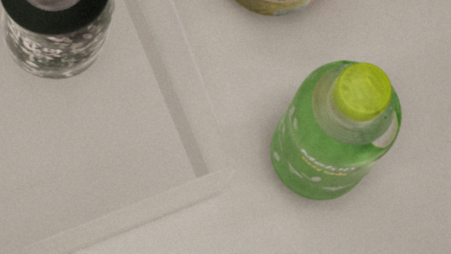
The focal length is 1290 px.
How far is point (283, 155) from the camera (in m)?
0.783
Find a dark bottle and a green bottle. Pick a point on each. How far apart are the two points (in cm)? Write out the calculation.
Dark bottle: pixel (43, 53), depth ≈ 77.6 cm
Green bottle: pixel (324, 166), depth ≈ 73.9 cm
Gap across the image ≈ 17.7 cm
Depth gap = 77.6 − 73.9 = 3.7 cm
Straight-line distance = √(gap across the image² + depth gap²) = √(17.7² + 3.7²) = 18.1 cm
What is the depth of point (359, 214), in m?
0.821
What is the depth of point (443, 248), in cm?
81.8
